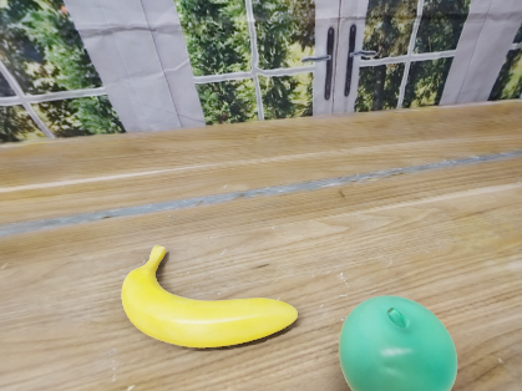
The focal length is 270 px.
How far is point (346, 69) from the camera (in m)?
0.572
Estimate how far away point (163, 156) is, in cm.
46.9
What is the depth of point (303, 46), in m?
0.524
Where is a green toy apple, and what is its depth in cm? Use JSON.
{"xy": [389, 375], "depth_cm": 14.6}
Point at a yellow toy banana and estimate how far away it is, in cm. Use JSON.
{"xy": [274, 315], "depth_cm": 21.8}
